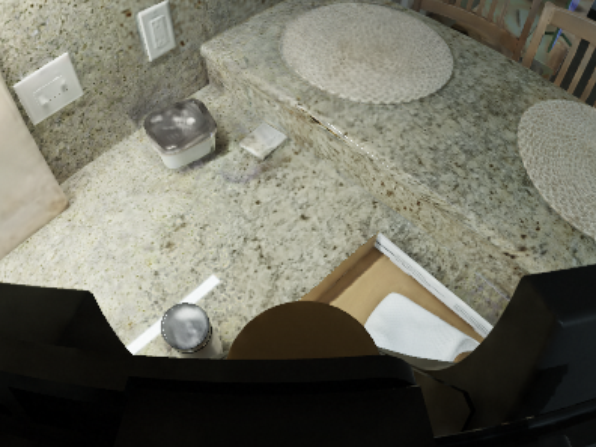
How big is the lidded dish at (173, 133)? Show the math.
Physical size ≈ 13.3 cm
Opposite edges: (152, 145), (213, 119)
Size in the image = √((213 - 152)² + (145 - 119)²) = 66 px
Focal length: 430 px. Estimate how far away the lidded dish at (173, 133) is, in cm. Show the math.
Distance from the camera = focal length · physical size / size in the image = 430 · 13.3 / 66 = 86.7 cm
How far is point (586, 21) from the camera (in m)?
0.892
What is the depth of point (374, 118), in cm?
77.7
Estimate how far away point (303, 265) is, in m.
0.717
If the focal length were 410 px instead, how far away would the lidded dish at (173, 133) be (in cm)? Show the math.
Distance from the camera = focal length · physical size / size in the image = 410 · 13.3 / 66 = 82.6 cm
